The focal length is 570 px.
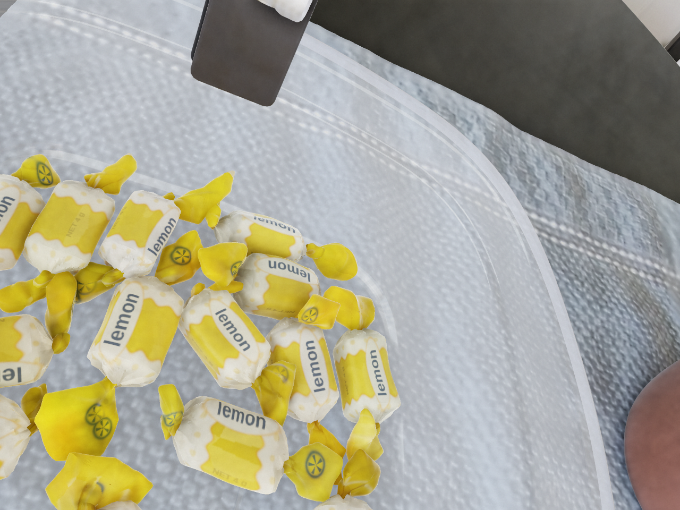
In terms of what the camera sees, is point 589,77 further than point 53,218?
Yes

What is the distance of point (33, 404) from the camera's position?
4.80 inches

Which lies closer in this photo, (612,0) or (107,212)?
(107,212)

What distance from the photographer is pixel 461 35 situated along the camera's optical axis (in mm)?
342

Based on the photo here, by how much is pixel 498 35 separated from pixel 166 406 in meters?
0.321

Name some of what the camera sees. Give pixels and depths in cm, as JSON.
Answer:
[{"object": "sweet", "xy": [362, 347], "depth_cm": 15.8}]

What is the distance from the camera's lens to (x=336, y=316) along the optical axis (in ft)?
0.519

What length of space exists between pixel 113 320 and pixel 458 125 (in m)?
0.204

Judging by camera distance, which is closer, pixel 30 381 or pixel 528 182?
pixel 30 381

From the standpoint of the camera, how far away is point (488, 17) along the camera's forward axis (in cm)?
36.5

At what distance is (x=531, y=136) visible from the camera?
1.010 feet

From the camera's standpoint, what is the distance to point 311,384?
14.5 centimetres

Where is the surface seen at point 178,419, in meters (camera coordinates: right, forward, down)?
(-0.036, 0.128, 0.037)

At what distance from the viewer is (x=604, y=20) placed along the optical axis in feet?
1.421

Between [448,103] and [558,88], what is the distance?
0.372 ft

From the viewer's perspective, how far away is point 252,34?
0.411 ft

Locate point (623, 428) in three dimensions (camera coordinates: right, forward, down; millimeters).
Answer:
(117, 235, 71)

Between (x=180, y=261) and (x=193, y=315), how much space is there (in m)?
0.016
